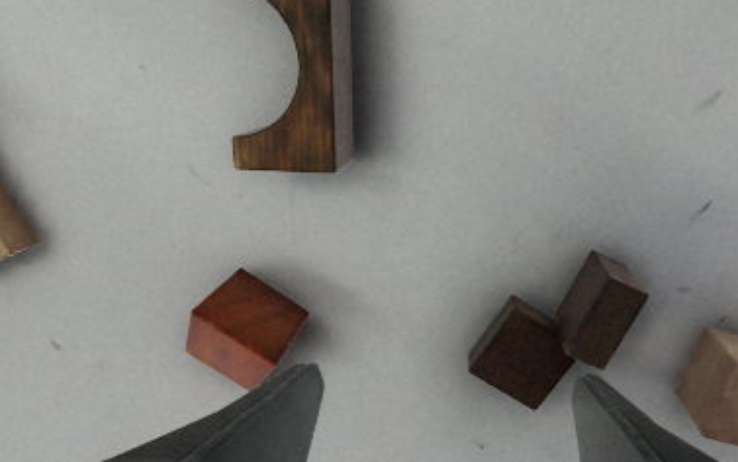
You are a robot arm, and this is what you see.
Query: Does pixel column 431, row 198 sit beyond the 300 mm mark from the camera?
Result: No.
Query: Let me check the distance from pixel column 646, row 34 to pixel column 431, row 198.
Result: Approximately 88 mm.
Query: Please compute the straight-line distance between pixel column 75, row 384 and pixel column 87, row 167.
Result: Approximately 87 mm.
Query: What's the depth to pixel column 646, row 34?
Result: Approximately 184 mm.
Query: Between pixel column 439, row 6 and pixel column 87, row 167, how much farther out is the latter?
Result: Approximately 34 mm.
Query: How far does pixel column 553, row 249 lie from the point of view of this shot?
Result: Approximately 207 mm.
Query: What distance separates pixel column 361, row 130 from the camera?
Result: Approximately 207 mm.
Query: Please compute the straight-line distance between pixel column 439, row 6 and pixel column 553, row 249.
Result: Approximately 89 mm.
